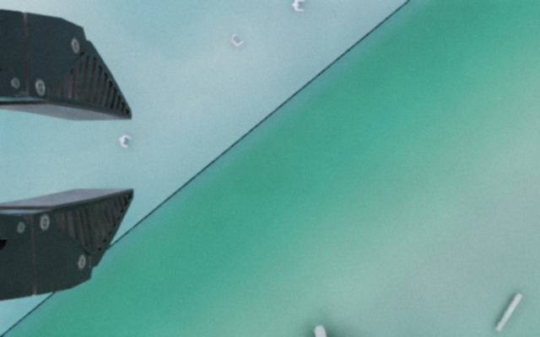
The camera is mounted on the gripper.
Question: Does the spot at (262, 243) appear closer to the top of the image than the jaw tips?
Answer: no

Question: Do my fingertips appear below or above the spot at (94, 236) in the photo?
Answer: above

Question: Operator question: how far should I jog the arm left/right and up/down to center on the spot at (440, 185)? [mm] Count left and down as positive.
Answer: (-173, 19)

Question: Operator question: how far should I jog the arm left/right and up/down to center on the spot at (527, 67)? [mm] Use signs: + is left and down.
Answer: (-224, -51)

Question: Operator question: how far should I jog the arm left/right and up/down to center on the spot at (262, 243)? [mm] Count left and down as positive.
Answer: (-66, 54)

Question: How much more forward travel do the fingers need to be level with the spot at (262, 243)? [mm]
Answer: 70

